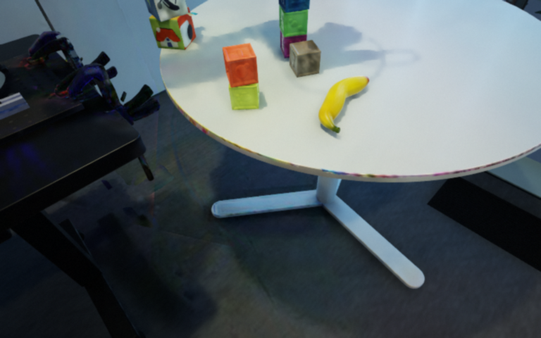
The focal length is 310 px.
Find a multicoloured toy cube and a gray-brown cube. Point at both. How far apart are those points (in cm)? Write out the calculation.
Multicoloured toy cube: pixel (180, 27), depth: about 76.4 cm
Gray-brown cube: pixel (308, 65), depth: about 68.0 cm
Difference across the image: about 32.6 cm
Depth difference = 76.4 - 68.0 = 8.4 cm
Total distance = sqrt(difference across the image^2 + depth difference^2) = sqrt(32.6^2 + 8.4^2) = 33.7 cm
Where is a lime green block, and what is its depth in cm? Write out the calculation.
Pixel: (247, 94)
Edges: (229, 96), (259, 96)
Span in pixels = 259 - 229 = 30 px
Physical span: about 5.6 cm
Depth = focal length * physical span / span in pixels = 310 * 5.6 / 30 = 57.9 cm
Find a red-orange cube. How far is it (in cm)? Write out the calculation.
Pixel: (235, 55)
Edges: (238, 45), (244, 85)
Span in pixels = sqrt((244 - 238)^2 + (85 - 45)^2) = 40 px
Physical span: about 7.4 cm
Depth = focal length * physical span / span in pixels = 310 * 7.4 / 40 = 57.4 cm
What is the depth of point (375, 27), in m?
0.844
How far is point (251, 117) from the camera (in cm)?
60.8
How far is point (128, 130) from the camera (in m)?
0.558
